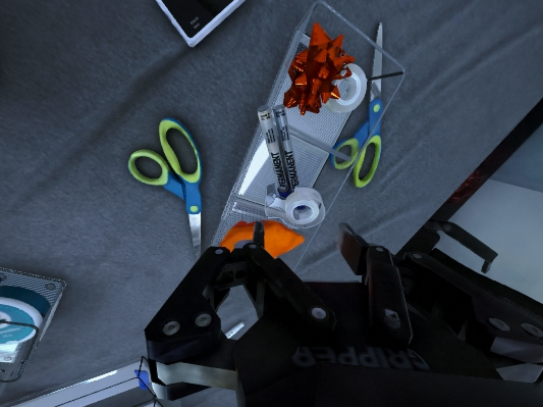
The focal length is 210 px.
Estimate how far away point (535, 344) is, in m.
0.07
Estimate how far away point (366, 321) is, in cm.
7.5
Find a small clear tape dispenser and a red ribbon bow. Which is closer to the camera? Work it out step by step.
Small clear tape dispenser: at (294, 216), depth: about 27.6 cm
Red ribbon bow: at (323, 54), depth: about 18.8 cm
Comparison: 18.8 < 27.6
Closer to the camera: red ribbon bow
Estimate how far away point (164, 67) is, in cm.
21.9
